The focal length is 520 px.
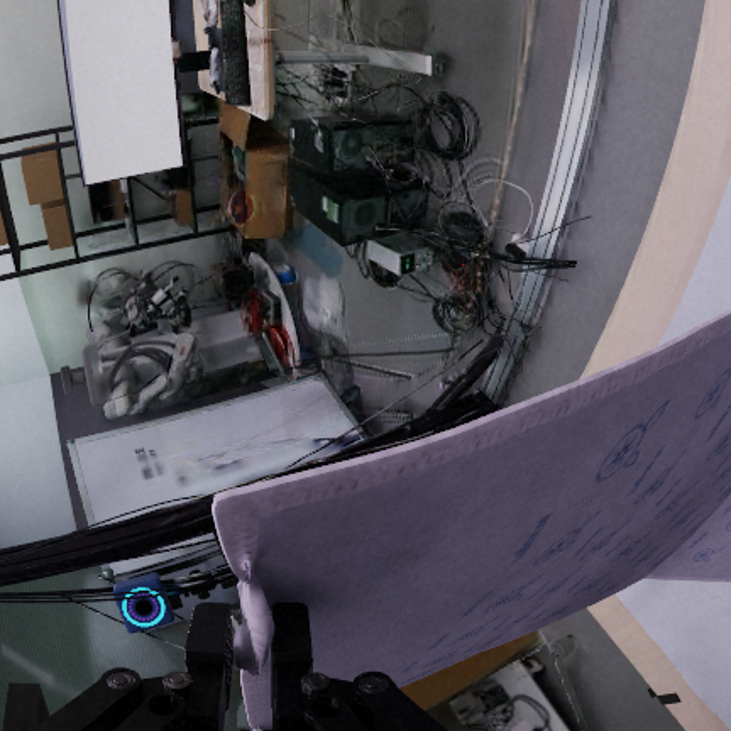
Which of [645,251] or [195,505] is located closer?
[645,251]

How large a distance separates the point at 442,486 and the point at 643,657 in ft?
2.653

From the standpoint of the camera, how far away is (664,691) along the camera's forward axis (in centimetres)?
60.5

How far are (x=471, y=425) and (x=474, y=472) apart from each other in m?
0.017

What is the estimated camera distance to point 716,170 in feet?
1.323

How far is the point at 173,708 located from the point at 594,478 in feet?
0.398

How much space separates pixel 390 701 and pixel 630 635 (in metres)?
0.793

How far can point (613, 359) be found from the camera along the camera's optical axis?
59.4 centimetres

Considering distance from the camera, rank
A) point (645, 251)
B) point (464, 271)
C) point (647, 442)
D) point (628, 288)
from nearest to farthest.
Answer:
point (647, 442) → point (645, 251) → point (628, 288) → point (464, 271)

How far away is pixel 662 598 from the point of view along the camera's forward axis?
1.881ft

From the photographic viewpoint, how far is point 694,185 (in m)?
0.430

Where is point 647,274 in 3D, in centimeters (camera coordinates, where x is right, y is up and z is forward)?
(31.9, 8.6, 51.7)

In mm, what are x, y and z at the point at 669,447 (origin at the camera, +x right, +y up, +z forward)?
(113, -34, 170)

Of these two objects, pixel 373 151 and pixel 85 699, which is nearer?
pixel 85 699

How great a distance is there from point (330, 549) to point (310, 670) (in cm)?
2.6

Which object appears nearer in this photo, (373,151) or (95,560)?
(95,560)

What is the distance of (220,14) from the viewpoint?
1.156 metres

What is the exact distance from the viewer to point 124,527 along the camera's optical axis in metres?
1.236

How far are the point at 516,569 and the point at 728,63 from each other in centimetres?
47.7

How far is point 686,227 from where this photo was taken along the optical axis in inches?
17.97

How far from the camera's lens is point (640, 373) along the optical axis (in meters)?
0.112

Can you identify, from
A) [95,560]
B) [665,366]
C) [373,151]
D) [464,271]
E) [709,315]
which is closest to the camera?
[665,366]

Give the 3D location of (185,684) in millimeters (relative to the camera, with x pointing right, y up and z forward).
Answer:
(-29, -59, 78)
